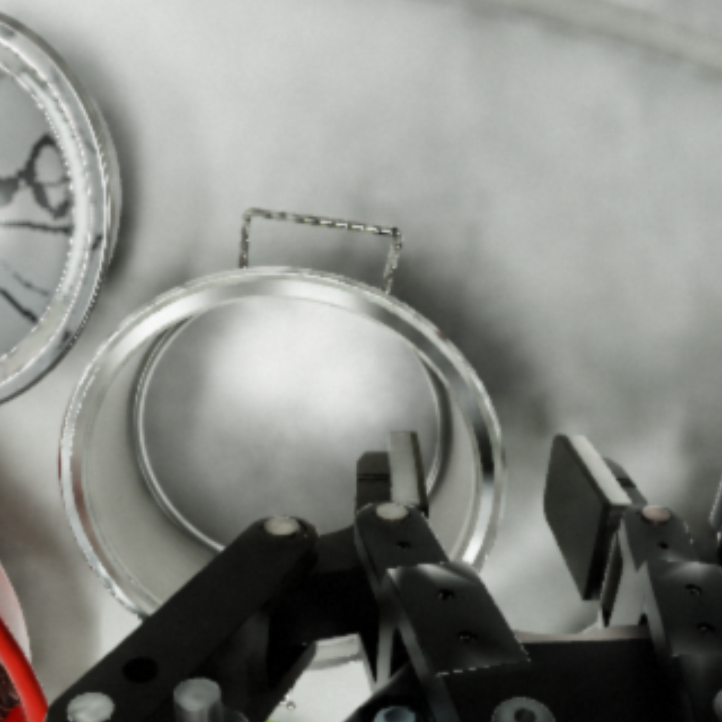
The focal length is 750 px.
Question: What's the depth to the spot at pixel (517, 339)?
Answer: Roughly 189 mm from the viewpoint.

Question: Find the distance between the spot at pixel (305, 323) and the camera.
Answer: About 185 mm.

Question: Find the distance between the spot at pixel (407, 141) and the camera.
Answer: Looks like 173 mm.

